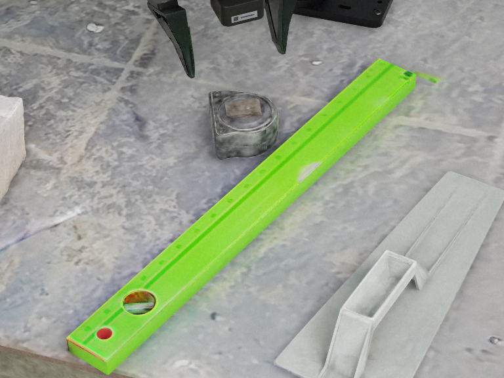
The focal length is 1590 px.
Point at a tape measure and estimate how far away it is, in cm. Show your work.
Pixel: (232, 123)
Opposite edges: (211, 125), (279, 120)
Size in the image = sqrt((279 - 211)^2 + (125 - 120)^2) = 68 px
True size: about 6.8 cm
Depth = focal length * true size / size in the image = 1590 * 6.8 / 68 = 159.0 cm
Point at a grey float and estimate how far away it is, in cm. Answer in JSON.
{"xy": [354, 320], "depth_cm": 135.6}
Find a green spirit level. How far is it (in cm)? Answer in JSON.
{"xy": [119, 328], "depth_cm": 139.6}
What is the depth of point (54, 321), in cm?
142.8
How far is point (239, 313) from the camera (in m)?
1.431
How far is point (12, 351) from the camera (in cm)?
141.2
